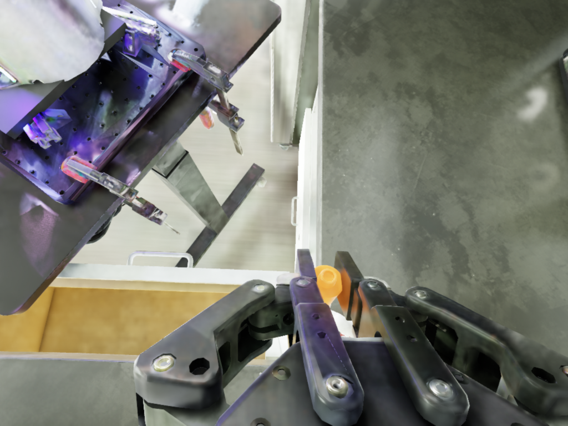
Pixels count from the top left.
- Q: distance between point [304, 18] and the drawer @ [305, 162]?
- About 393 millimeters.
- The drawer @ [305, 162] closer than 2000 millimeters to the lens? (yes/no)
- Yes.
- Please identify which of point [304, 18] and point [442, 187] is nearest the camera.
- Going with point [442, 187].
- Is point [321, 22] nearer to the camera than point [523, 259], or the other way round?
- point [523, 259]
